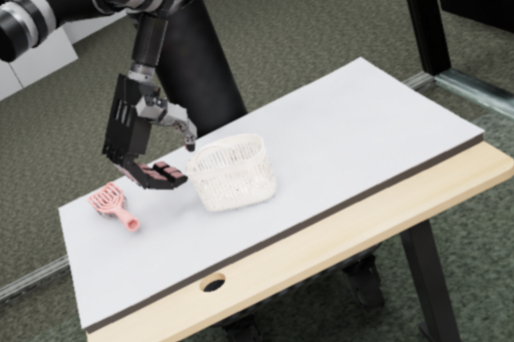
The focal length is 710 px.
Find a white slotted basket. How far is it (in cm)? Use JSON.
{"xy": [255, 163], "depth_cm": 133.1}
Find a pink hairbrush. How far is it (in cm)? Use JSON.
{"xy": [117, 208], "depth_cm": 154.8}
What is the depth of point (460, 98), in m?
2.666
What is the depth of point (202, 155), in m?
1.441
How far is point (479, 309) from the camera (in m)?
1.848
